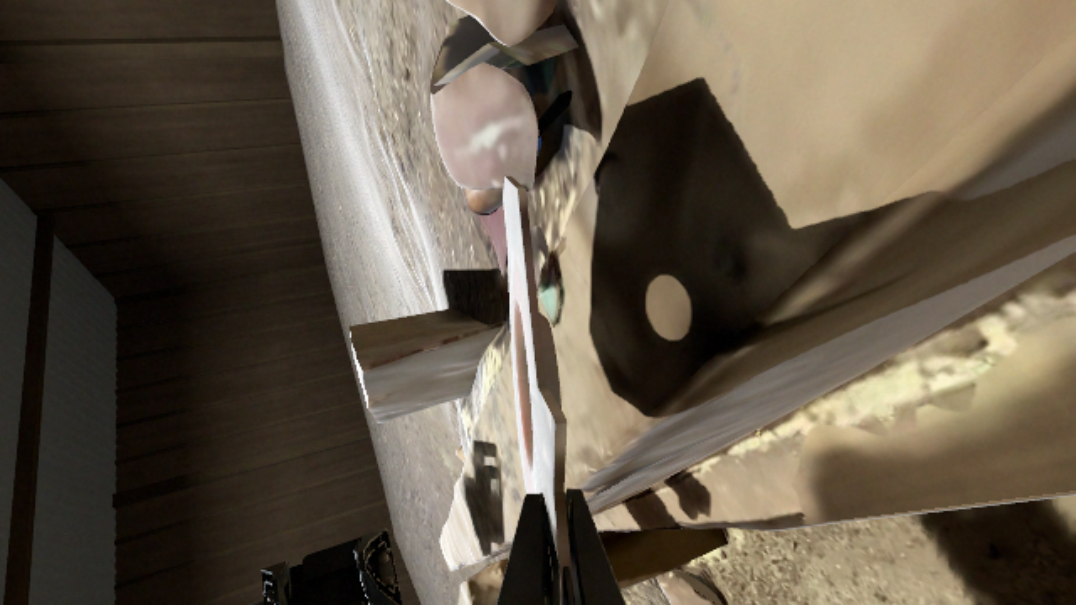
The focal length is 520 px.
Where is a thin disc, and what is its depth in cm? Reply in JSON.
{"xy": [543, 382], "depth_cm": 10.9}
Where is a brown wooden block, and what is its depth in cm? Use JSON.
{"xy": [446, 352], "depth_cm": 40.8}
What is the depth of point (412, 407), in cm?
57.6
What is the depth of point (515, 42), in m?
0.206
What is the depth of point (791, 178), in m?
0.109
